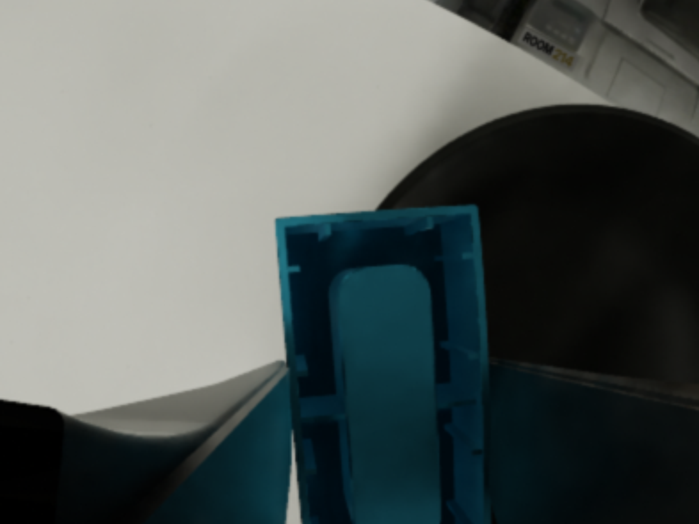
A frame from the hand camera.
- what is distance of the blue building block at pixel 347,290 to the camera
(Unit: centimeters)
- 8.9 cm
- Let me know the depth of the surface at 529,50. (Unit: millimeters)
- 876 mm
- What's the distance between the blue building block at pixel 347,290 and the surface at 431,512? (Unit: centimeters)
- 3.9 cm
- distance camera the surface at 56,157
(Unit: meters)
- 0.214 m
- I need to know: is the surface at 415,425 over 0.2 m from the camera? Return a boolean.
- false
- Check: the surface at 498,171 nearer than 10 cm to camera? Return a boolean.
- false
